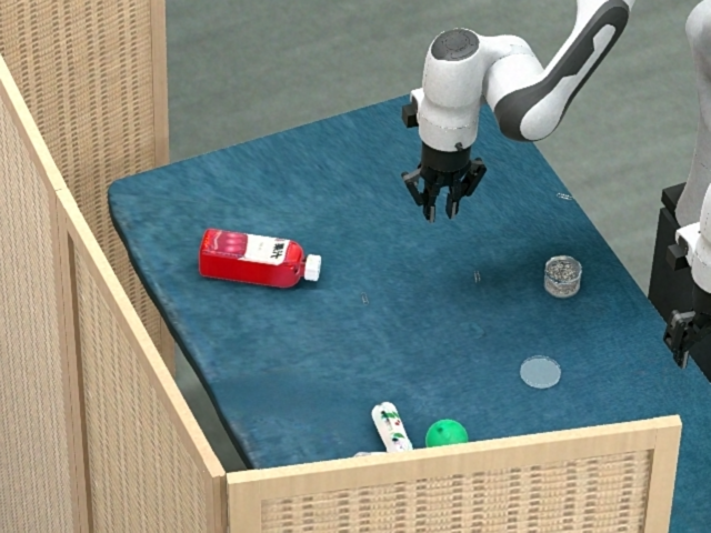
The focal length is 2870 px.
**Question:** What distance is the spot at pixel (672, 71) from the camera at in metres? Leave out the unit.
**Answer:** 6.06

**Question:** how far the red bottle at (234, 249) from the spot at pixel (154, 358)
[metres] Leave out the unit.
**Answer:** 1.40

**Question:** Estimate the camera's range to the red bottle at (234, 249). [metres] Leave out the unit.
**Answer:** 4.53

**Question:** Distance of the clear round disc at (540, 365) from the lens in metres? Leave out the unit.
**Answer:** 4.45

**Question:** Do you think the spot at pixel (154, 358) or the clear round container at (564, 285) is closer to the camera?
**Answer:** spot at pixel (154, 358)

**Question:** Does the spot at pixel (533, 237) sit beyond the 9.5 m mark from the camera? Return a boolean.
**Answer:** false

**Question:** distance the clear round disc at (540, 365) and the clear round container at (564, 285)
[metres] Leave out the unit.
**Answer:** 0.16

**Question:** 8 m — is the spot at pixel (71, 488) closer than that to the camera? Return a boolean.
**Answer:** true

